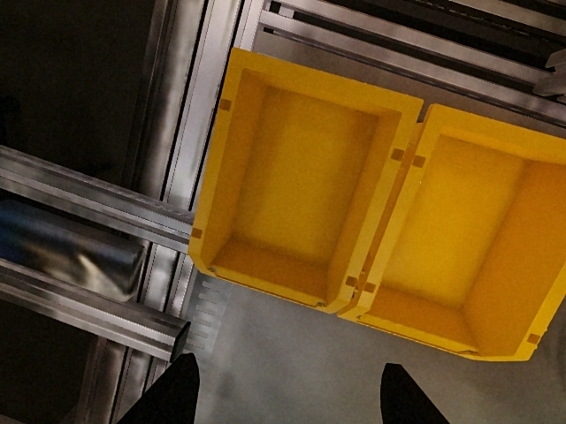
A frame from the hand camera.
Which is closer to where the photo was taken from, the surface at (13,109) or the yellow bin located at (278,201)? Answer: yellow bin located at (278,201)
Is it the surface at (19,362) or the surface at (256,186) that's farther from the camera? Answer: surface at (19,362)
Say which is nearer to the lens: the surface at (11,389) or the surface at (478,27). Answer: surface at (478,27)
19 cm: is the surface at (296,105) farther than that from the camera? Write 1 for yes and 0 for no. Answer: 1
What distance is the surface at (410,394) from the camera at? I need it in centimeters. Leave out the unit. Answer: 7.9
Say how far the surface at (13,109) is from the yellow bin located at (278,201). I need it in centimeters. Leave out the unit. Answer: 122.6
